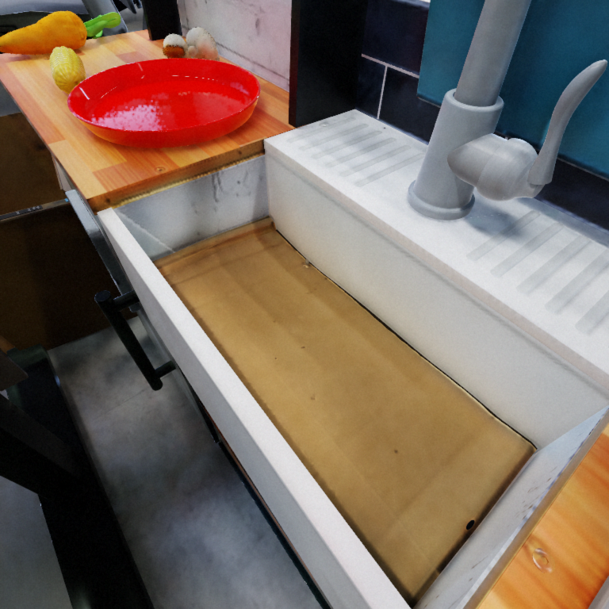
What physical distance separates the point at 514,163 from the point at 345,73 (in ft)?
0.711

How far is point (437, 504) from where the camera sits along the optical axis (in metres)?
0.224

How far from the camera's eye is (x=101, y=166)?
30.6 centimetres

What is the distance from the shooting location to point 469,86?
21.1 centimetres

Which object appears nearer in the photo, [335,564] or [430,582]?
[335,564]

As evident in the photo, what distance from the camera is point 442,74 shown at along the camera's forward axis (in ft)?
0.873

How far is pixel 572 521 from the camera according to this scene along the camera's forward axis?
0.143 m

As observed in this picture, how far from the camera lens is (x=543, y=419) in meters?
0.236

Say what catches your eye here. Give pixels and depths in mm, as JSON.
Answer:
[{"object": "grey tap", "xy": [501, 26], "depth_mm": 188}, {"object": "red plate", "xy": [167, 101], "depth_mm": 379}, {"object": "carrot", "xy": [43, 35], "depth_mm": 460}, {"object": "yellow corn", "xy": [63, 65], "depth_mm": 369}]

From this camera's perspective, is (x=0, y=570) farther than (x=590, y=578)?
Yes

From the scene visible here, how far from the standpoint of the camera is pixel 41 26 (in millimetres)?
458

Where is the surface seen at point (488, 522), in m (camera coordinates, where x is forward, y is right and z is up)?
(0.205, 0.103, -0.122)

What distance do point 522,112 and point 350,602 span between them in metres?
0.297

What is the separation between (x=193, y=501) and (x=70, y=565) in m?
0.189

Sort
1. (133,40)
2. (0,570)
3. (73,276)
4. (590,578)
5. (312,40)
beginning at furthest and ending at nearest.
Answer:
1. (73,276)
2. (0,570)
3. (133,40)
4. (312,40)
5. (590,578)

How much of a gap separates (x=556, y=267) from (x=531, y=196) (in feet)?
0.177

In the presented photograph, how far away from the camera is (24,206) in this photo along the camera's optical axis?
935 millimetres

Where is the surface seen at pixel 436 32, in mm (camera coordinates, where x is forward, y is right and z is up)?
(254, 92, 189)
